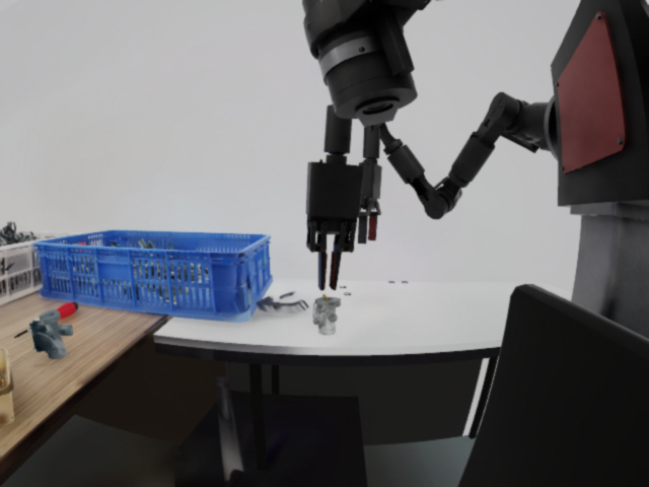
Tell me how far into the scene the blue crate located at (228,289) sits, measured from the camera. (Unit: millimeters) The depth is 605 mm.
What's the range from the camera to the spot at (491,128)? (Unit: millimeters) It's roughly 681 mm from the lens.
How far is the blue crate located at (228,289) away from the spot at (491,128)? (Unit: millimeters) Estimated: 711 mm.
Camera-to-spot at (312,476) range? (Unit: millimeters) Estimated at 652 mm.
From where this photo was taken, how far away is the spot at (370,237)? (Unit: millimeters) Its depth is about 934 mm.
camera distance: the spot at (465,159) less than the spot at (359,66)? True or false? false
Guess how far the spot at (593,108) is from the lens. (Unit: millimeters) I'd estimate 264 mm.
